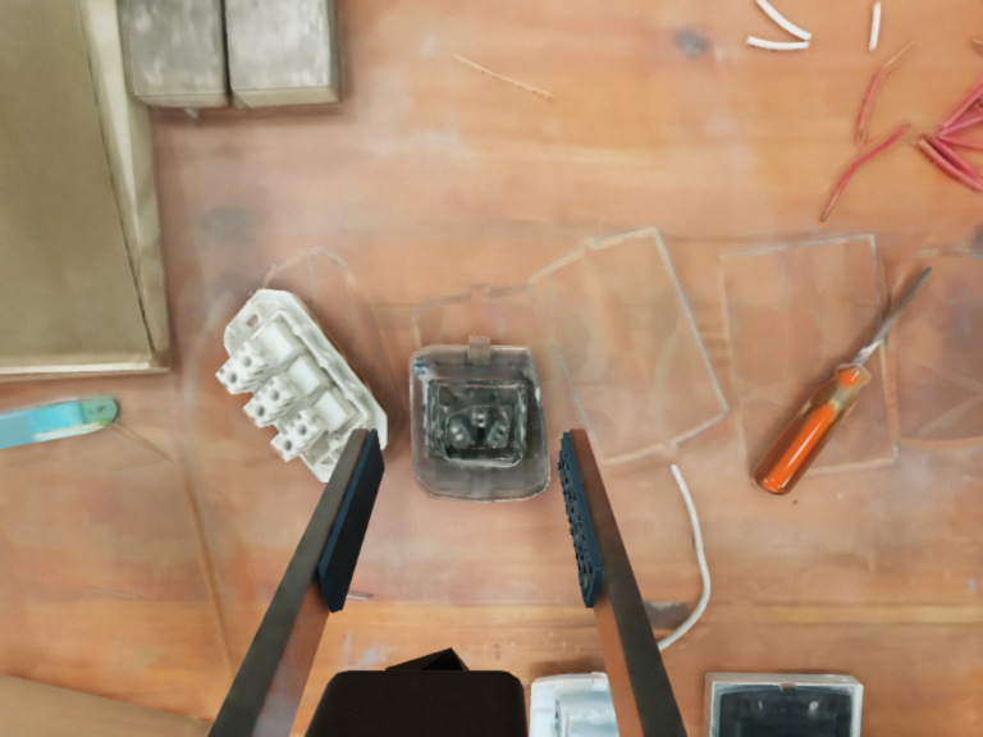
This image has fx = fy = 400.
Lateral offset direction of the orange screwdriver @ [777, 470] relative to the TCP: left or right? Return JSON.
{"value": "right"}
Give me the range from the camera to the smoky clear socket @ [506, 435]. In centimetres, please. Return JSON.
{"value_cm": 19.0}
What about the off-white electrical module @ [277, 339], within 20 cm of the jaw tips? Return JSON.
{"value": true}
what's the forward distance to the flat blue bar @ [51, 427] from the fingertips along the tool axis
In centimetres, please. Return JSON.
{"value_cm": 5.5}
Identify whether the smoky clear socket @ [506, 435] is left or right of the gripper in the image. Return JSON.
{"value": "right"}
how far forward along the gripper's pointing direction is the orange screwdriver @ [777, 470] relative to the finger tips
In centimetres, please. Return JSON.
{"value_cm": 3.6}
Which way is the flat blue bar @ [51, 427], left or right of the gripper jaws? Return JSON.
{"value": "left"}
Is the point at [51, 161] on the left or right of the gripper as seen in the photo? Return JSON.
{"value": "left"}
